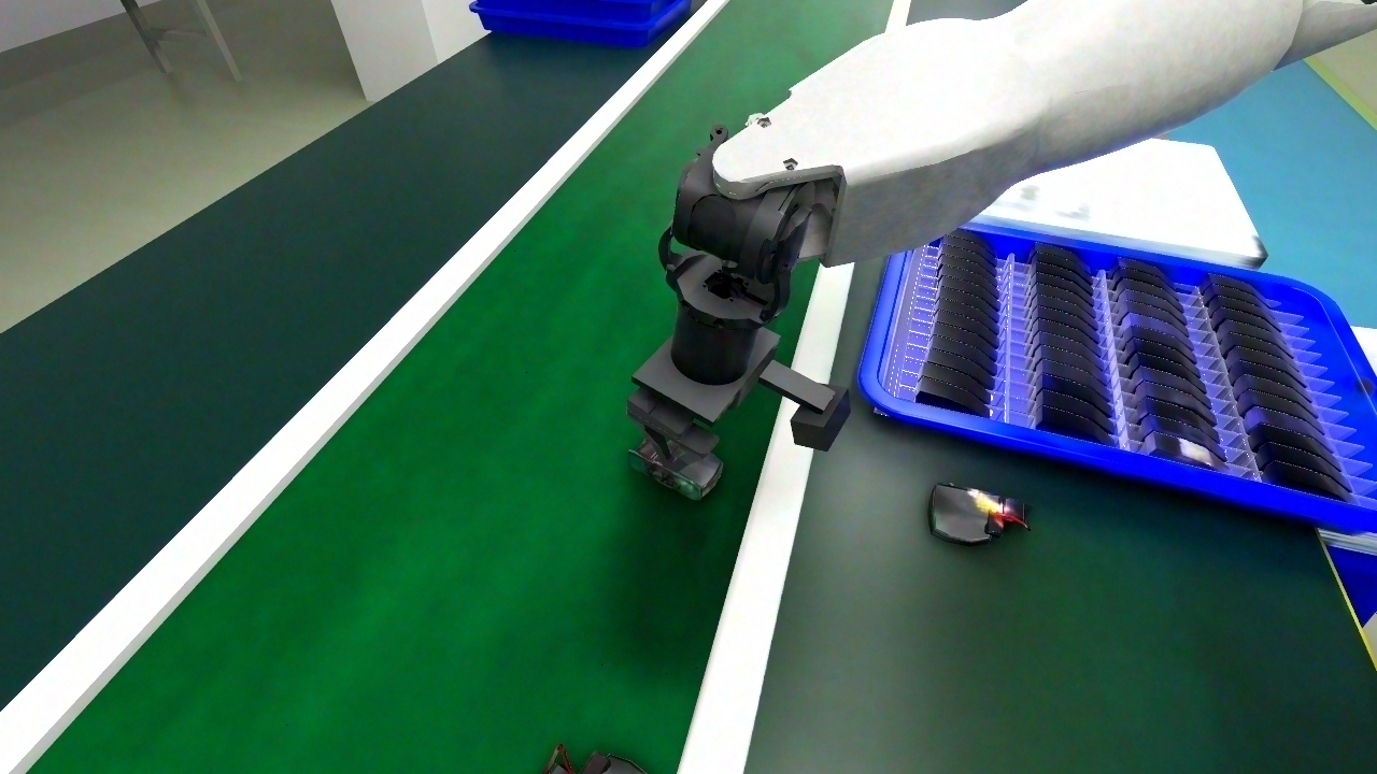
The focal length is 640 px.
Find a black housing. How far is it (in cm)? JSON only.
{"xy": [1061, 402], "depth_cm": 55.9}
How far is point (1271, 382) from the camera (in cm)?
57.5
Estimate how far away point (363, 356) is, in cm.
66.1
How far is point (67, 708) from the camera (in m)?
0.42
